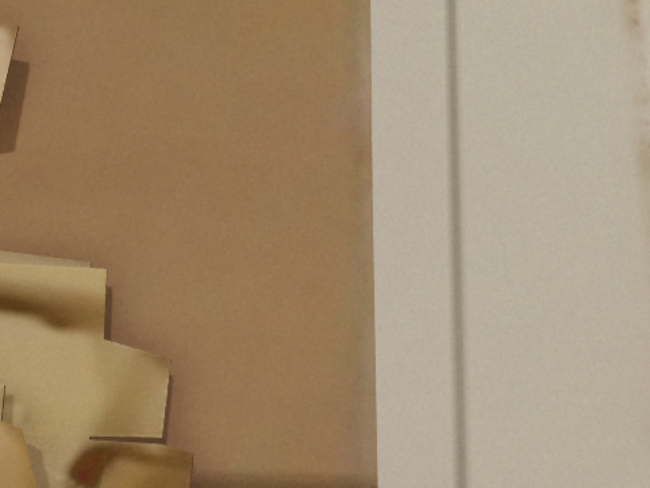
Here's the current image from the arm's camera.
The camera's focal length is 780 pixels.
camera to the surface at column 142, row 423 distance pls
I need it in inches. Roughly 4.6 inches.
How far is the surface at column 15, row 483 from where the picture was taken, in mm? Roughly 101 millimetres.
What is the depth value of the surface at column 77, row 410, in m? Roughly 0.118 metres.
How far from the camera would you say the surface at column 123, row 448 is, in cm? Roughly 11.7 centimetres.
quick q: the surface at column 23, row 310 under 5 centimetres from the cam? Nope.
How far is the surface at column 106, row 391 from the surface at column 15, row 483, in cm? Roughly 2.1 centimetres.
